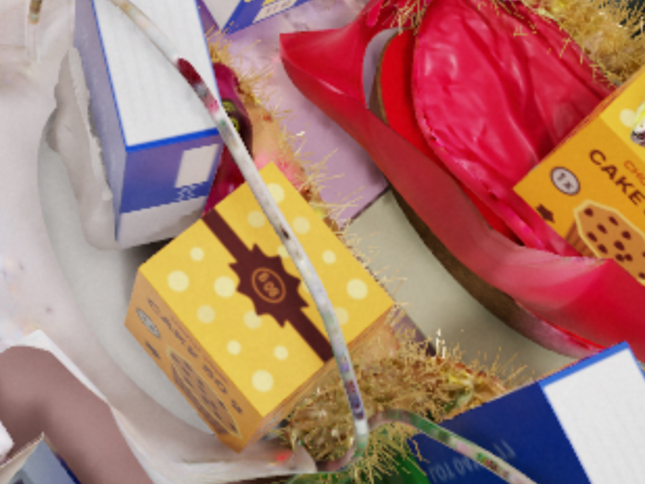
pixel (92, 19) camera range = 67.6 centimetres
distance camera to pixel (21, 466) = 75.8 centimetres
est. distance pixel (211, 261) to pixel (426, 401) = 16.3 centimetres
